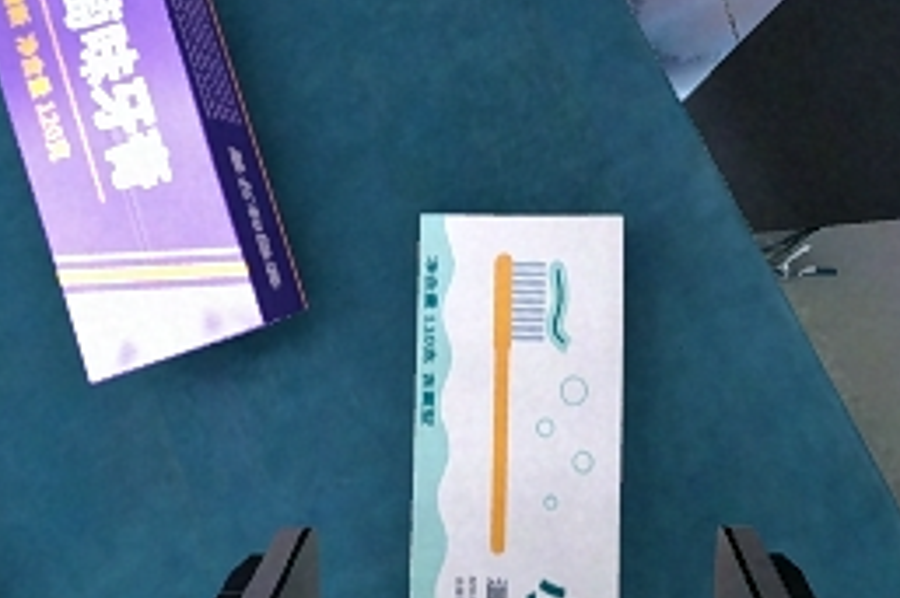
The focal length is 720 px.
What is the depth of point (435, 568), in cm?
20.1
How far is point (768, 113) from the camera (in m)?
0.503
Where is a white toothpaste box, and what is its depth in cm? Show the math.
Pixel: (551, 529)
Opposite edges: (413, 487), (619, 491)
Span in the image = √((619 − 413)² + (491 − 487)²) = 206 px
Physical span ≈ 5.8 cm
Depth = focal length × physical span / span in the image = 720 × 5.8 / 206 = 20.3 cm
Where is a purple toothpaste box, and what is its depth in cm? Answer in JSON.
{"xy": [169, 120], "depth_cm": 21.6}
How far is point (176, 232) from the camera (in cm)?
21.3
